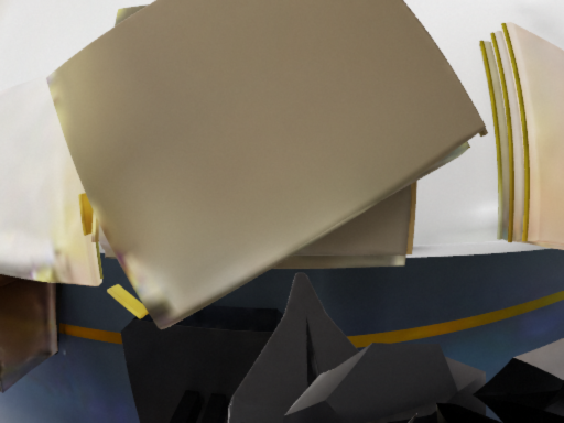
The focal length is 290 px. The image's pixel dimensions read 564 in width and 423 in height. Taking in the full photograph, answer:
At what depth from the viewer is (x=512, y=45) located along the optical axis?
313 millimetres

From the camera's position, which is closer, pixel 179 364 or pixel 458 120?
pixel 458 120

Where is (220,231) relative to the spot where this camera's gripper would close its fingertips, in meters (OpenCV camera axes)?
(-0.066, -0.014, 0.133)

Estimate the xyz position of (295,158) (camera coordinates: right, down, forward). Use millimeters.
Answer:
(13, -50, 269)

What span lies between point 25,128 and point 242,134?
0.428 meters

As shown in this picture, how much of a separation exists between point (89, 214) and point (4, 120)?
316 mm

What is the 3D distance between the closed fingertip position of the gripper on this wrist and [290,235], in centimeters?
13.5

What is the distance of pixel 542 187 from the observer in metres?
0.308

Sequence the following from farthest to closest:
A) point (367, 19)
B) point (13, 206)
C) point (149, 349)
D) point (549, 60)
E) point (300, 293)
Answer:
1. point (149, 349)
2. point (13, 206)
3. point (549, 60)
4. point (367, 19)
5. point (300, 293)

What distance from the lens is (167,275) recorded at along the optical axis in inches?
10.61

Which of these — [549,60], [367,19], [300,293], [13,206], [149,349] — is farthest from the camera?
[149,349]

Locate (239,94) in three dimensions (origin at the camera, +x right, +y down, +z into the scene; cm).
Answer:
(-4.1, -11.4, 26.7)

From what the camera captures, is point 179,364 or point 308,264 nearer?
point 308,264

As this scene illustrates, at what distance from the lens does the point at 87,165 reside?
0.875 feet

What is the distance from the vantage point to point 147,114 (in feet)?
0.875

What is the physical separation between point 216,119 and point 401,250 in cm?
25.8

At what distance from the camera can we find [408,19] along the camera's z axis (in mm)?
264

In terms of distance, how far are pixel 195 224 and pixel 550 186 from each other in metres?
0.487

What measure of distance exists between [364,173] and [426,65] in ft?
0.479

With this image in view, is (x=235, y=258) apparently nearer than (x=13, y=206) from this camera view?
Yes

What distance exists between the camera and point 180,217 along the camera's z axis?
0.881ft

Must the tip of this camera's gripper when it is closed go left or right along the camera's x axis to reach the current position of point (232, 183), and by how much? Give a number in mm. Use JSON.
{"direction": "left", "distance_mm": 54}

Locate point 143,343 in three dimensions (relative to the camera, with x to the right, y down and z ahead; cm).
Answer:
(-47.3, 45.0, 85.8)

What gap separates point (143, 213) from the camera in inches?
10.52

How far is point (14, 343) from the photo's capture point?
734 mm

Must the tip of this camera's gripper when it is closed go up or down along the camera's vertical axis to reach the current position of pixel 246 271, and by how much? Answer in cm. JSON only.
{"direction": "down", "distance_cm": 2.3}

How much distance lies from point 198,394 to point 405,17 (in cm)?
112.5
